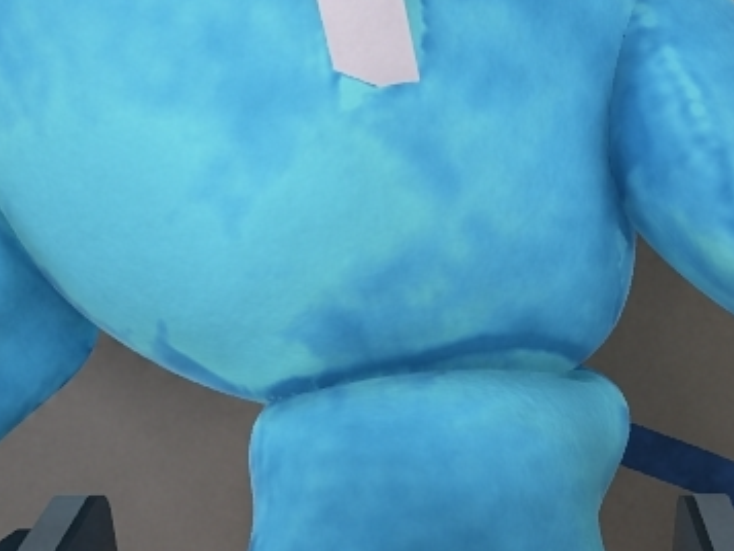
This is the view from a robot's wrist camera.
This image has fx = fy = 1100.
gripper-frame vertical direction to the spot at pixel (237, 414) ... down
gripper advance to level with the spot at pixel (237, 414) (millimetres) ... 67
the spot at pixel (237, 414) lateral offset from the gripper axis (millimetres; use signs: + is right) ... -39
